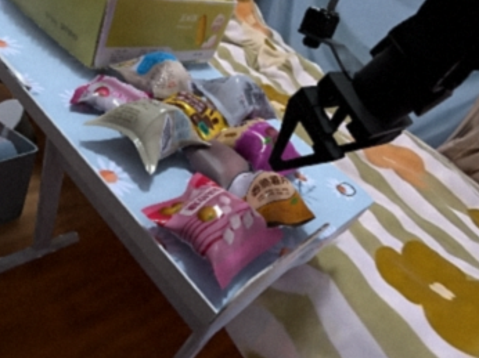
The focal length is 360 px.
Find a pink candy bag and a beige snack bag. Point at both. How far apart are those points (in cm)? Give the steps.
Pink candy bag: pixel (220, 221), depth ≈ 34.6 cm
Beige snack bag: pixel (146, 122), depth ≈ 41.2 cm
Offset in the image plane ≈ 13.5 cm
Depth offset = 41.2 - 34.6 = 6.6 cm
Distance = sqrt(offset in the image plane^2 + depth offset^2) = sqrt(13.5^2 + 6.6^2) = 15.0 cm
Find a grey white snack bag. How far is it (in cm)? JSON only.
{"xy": [223, 96], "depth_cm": 55.0}
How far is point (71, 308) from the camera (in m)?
1.07
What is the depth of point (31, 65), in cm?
51.0
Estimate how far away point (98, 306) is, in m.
1.11
